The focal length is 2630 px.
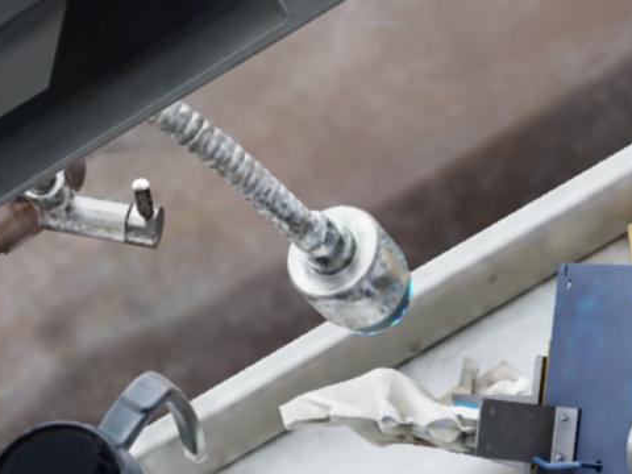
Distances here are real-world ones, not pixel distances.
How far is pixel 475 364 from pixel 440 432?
0.061 m

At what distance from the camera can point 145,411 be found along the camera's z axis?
1258 millimetres

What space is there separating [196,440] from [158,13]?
31.30 inches

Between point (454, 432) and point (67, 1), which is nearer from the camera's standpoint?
point (67, 1)

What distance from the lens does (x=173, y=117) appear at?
111.7 cm

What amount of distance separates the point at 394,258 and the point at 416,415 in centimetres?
12.3

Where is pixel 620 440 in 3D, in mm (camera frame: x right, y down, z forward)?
(135, 90, 1163)

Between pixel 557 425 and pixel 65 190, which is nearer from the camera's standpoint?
pixel 557 425

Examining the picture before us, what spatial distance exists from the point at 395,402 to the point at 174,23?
0.786 m

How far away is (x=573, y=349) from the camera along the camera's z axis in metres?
1.203

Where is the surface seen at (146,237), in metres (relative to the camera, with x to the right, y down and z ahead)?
(-0.088, 0.000, 1.371)

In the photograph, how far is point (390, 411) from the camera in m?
1.284

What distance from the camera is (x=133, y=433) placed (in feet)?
4.125

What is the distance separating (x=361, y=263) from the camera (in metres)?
1.178

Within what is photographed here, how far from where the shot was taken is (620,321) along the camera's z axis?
1.174 meters

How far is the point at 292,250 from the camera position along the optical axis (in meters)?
1.198

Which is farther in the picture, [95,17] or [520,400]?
[520,400]
